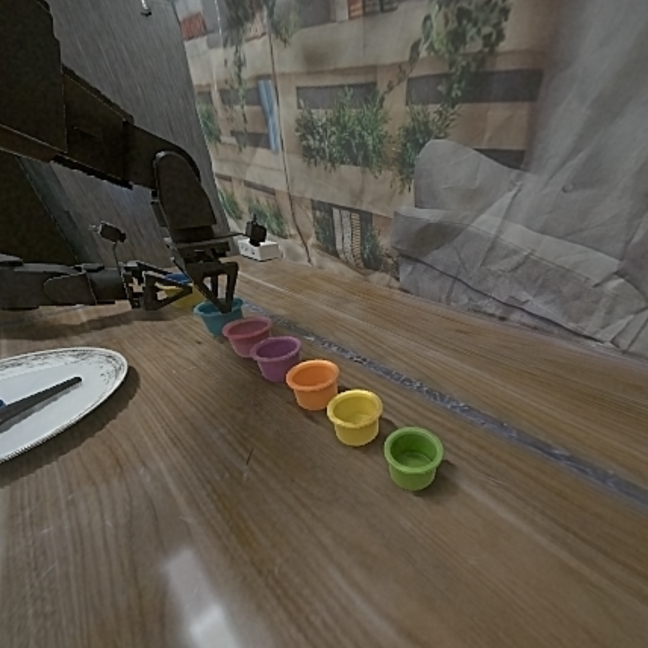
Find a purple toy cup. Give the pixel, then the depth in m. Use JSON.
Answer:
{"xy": [273, 355], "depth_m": 0.435}

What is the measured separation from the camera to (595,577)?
123mm

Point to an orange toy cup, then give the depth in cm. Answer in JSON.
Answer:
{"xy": [314, 377], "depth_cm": 36.7}

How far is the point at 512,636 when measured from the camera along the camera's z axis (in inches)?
4.42

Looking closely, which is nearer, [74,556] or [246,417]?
[74,556]

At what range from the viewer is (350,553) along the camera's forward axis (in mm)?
179

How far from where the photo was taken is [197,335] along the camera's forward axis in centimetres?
57.1

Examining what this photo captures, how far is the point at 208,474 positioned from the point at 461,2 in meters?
0.612

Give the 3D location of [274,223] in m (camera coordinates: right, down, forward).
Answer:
(-0.107, -0.268, 1.002)

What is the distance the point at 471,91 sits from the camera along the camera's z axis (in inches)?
17.22

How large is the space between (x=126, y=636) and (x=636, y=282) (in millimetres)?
597

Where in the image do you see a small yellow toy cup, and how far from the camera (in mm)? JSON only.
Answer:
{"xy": [364, 424], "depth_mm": 250}

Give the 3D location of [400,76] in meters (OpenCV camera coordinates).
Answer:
(0.139, -0.366, 0.520)

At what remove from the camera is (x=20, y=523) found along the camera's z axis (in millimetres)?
267

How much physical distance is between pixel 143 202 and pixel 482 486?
2.351 metres

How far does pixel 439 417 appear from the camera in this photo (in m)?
0.285

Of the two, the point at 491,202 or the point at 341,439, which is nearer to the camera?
the point at 341,439

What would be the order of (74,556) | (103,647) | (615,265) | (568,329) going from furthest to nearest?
1. (568,329)
2. (615,265)
3. (74,556)
4. (103,647)

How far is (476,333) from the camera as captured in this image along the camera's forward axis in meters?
0.445

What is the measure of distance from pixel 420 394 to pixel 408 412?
0.037 m

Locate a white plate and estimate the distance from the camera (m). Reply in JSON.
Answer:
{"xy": [11, 373], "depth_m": 0.502}

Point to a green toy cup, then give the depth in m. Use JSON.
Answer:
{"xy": [412, 453], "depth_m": 0.241}
